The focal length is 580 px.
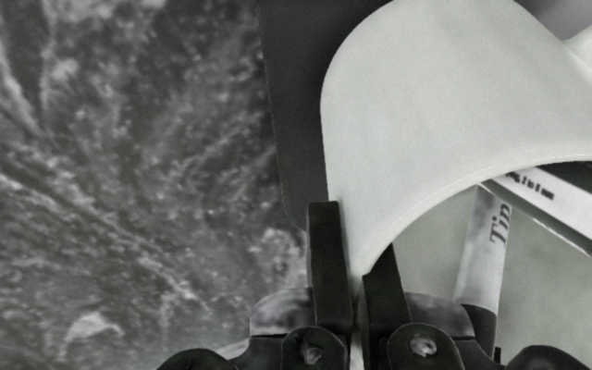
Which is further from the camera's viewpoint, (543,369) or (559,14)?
(559,14)

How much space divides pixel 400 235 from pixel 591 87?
0.085m

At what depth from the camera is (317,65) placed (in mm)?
205

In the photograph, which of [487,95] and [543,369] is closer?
[543,369]

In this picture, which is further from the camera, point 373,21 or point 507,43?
point 373,21

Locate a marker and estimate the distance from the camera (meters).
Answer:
(489,258), 0.144 meters

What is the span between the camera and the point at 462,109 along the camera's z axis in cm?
11.6

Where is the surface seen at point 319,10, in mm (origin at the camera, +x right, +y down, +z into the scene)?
(8, -59, 193)

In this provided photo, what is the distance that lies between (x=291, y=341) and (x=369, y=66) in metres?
0.085

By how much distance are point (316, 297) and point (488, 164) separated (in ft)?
0.131

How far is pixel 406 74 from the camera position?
138 mm

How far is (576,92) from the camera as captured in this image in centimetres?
11.6

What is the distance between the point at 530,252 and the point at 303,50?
0.329 feet

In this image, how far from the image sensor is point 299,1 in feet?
0.629

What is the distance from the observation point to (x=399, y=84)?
5.38 inches

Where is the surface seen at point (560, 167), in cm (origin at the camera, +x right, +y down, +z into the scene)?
(5.0, -0.3, 10.8)

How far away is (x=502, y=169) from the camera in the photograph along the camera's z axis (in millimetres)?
100

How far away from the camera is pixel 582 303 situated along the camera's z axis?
0.155 meters
